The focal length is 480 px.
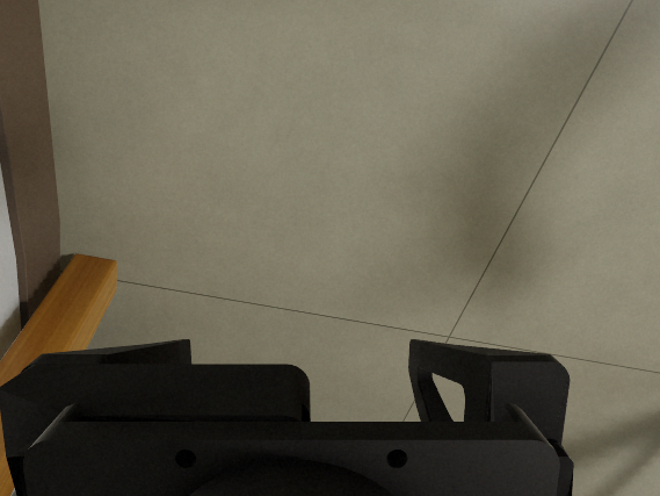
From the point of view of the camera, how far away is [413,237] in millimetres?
627

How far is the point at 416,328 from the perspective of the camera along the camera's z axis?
0.719m

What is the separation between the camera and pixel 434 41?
0.492 metres

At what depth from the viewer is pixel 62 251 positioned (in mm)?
613

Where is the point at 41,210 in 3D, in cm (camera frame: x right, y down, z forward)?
(-33.1, -4.2, 52.8)

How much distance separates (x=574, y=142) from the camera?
1.848ft

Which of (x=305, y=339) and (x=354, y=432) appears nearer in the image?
(x=354, y=432)

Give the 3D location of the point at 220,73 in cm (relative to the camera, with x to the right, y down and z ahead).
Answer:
(-11.6, -18.5, 49.8)

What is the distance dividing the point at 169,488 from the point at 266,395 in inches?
0.99

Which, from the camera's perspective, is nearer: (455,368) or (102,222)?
(455,368)

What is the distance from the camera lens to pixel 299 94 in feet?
1.689

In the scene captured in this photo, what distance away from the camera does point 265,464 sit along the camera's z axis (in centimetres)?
8.9

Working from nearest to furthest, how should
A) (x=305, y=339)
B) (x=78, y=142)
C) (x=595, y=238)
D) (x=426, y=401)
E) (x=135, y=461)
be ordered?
(x=135, y=461) < (x=426, y=401) < (x=78, y=142) < (x=595, y=238) < (x=305, y=339)

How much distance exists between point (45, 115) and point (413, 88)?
40.1 cm

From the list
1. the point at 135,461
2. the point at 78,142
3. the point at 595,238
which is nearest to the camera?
the point at 135,461

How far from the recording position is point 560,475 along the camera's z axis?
12.0cm

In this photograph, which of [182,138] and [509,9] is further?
[182,138]

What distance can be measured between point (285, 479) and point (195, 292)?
605mm

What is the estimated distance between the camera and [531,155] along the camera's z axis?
1.869 feet

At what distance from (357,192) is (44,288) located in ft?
1.357

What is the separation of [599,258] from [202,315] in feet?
1.823

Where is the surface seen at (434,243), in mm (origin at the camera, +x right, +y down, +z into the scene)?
(137, -6, 634)

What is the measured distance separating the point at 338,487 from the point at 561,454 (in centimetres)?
6.5
